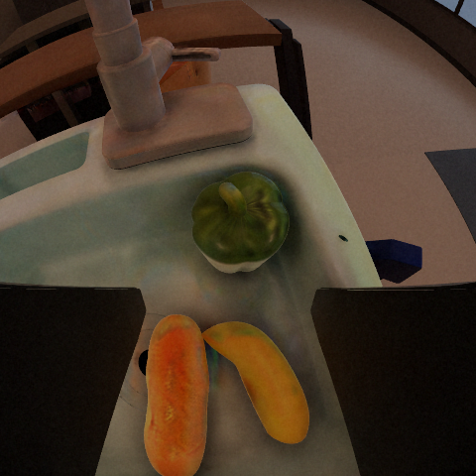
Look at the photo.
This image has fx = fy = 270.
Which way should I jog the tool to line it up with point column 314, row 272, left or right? Right!
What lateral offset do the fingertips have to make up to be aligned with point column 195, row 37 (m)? Roughly 0.033 m to the left for point column 195, row 37.
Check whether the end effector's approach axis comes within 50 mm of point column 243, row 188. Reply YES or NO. YES.
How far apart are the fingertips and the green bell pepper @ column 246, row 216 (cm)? Distance is 4.2 cm.
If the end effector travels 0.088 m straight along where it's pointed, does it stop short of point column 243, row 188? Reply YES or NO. NO.
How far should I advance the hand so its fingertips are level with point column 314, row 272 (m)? Looks like 0.027 m.
